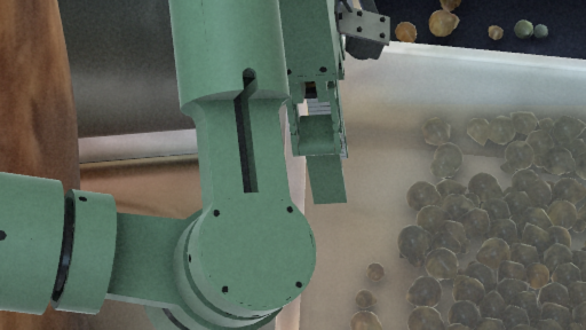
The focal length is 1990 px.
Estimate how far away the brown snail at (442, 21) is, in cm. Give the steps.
True span: about 2.5 cm
Edge pixels: (431, 33), (450, 13)
Span in the image = sqrt((450 - 431)^2 + (33 - 13)^2) = 28 px
Depth = focal length * true span / span in the image = 1990 * 2.5 / 28 = 177.7 cm
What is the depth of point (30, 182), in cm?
110.3
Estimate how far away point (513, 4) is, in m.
1.883
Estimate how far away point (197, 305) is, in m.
1.120
